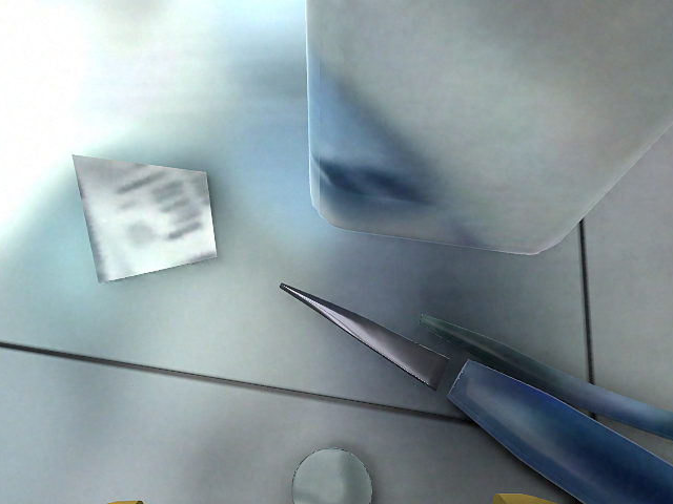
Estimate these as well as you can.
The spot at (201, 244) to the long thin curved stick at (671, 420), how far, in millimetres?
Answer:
141 mm
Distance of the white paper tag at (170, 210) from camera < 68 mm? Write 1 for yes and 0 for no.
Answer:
0
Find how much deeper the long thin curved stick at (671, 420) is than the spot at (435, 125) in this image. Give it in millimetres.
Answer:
26 mm
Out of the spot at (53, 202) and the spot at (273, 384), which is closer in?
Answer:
the spot at (273, 384)
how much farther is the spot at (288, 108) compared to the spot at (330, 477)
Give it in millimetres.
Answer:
62 mm
